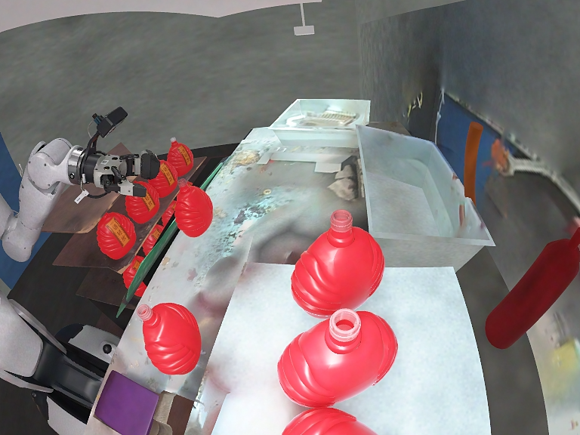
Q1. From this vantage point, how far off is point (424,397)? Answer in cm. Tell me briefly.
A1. 22.3 centimeters.

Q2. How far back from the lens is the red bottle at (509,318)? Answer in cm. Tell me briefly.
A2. Somewhere near 29.6 centimeters.

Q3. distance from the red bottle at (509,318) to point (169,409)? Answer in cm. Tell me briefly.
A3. Close to 54.5 centimeters.

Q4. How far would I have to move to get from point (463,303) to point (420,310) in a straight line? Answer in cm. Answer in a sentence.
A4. My estimate is 7.9 centimeters.

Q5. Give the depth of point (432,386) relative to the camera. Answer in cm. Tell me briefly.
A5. Somewhere near 23.2 centimeters.

